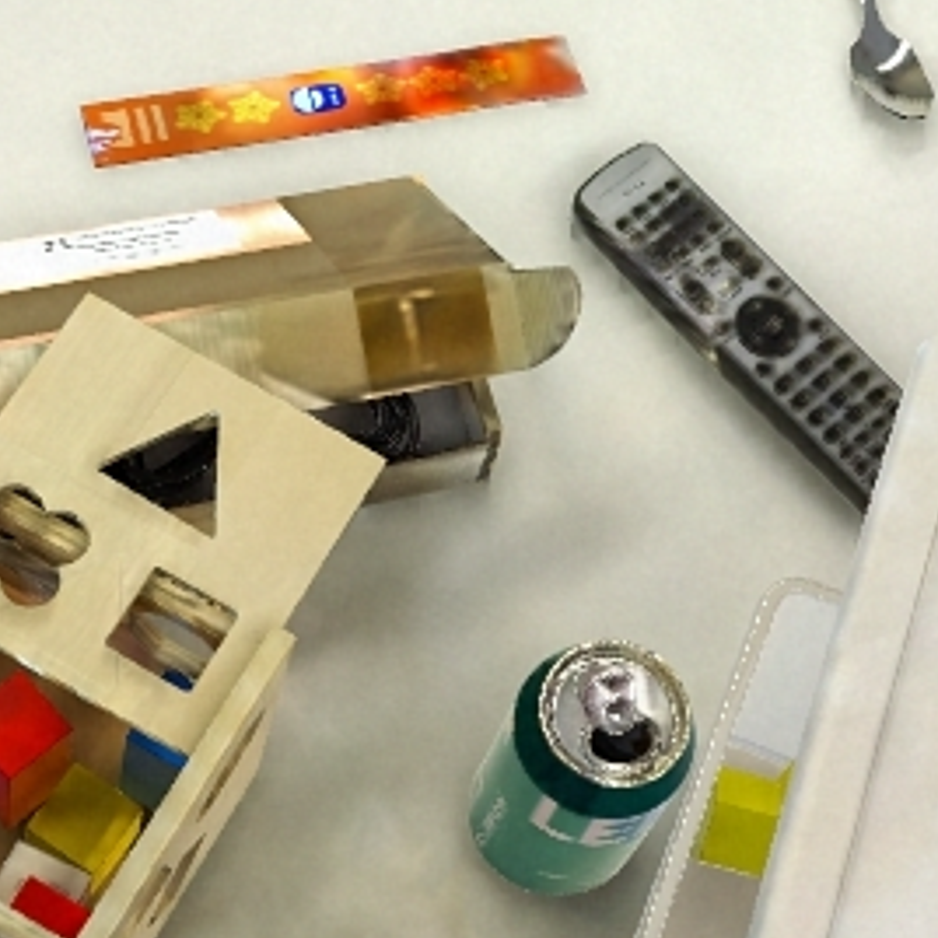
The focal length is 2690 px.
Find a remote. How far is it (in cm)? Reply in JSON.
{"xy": [694, 271], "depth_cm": 113.8}
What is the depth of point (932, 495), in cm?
99.0
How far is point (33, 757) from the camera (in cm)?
94.2
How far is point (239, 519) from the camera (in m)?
0.933
